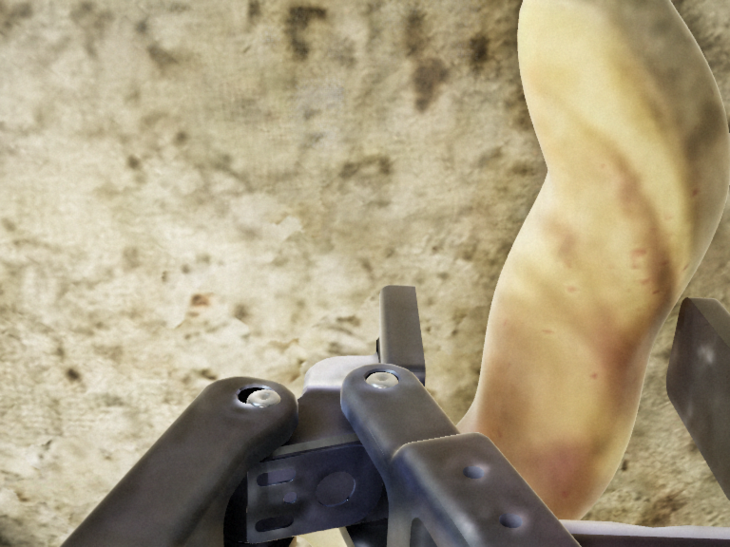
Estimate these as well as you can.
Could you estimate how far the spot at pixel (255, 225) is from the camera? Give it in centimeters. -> 18.1 centimeters
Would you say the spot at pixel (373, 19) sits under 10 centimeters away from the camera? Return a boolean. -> false
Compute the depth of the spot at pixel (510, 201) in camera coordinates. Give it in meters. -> 0.182 meters
